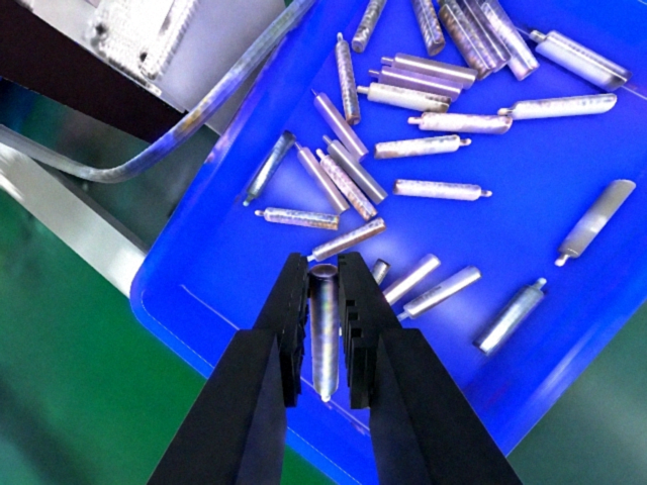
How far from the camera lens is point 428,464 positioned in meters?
0.02

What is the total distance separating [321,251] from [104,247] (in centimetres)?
19.9

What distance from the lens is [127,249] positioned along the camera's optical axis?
0.18m

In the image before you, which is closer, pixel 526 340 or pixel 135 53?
pixel 135 53

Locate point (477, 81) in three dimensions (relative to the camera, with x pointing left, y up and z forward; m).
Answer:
(-0.110, 0.115, 0.144)

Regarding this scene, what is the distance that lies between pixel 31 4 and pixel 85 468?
1.266ft

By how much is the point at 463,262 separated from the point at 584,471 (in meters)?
0.18

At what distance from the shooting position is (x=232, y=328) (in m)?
0.16

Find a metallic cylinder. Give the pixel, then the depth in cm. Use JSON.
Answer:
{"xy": [320, 309], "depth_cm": 6.6}

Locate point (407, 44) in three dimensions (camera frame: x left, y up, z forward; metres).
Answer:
(-0.062, 0.146, 0.148)

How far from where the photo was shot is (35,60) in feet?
0.32

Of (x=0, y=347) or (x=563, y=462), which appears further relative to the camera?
(x=0, y=347)

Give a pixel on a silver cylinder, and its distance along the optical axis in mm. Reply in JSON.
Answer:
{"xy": [623, 187], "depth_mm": 127}

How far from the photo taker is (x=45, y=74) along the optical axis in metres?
0.10

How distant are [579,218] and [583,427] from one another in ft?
0.51

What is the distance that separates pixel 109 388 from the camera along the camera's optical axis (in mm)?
197

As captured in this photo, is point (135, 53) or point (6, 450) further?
point (6, 450)

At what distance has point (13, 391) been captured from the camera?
0.698ft

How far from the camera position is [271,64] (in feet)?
0.43
